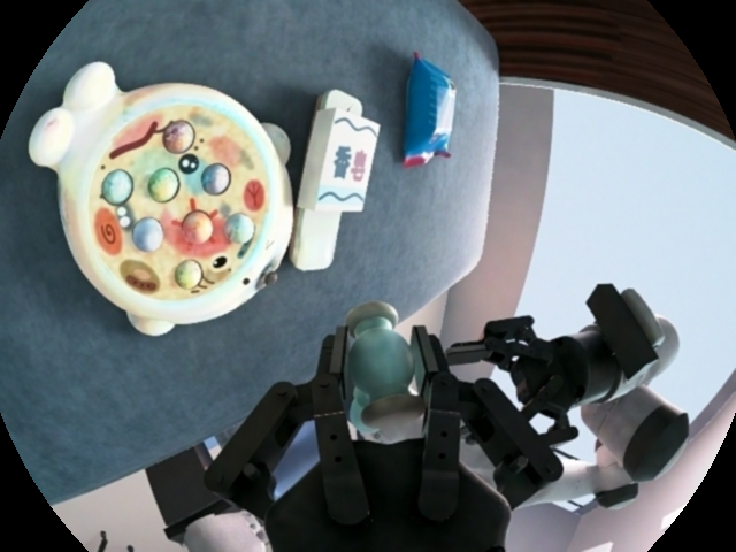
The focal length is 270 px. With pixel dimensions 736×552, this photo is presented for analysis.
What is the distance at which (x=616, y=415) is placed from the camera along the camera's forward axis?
7.53 inches

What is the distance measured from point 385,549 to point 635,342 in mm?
228

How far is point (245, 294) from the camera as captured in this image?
236 mm

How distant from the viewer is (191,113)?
5.28 inches

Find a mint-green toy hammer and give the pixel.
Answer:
(374,409)

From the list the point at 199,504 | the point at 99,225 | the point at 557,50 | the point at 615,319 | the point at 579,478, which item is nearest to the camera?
the point at 99,225

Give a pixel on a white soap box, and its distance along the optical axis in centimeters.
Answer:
(326,182), 23.3 centimeters

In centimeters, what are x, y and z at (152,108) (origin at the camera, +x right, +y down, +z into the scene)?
(-14.2, -11.0, 11.3)

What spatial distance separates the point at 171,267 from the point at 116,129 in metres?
0.109

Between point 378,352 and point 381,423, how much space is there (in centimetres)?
3.7

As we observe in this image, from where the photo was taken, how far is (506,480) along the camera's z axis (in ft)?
0.236

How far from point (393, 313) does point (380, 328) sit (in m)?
0.017

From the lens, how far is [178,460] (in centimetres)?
36.8

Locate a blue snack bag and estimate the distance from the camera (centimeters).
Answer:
(430,96), 30.9 centimeters

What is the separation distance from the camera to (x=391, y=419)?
0.383ft

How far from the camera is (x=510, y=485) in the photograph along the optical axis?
69 mm

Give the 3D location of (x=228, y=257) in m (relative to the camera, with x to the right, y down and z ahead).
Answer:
(-0.112, -0.015, 0.197)

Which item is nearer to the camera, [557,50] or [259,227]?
[259,227]

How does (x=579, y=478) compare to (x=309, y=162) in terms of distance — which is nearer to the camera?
(x=309, y=162)

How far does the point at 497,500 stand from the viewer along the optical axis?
61mm
